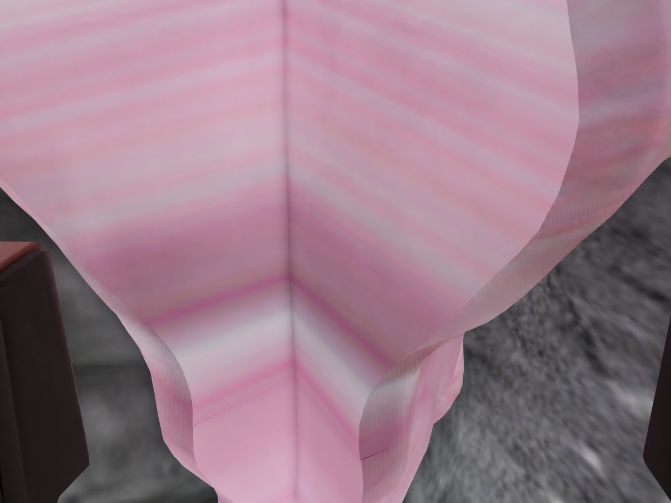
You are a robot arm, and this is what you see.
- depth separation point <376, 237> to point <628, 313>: 63 millimeters
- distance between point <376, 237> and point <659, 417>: 37 millimeters
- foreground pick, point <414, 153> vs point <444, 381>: point <414, 153>
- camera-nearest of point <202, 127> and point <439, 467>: point <202, 127>
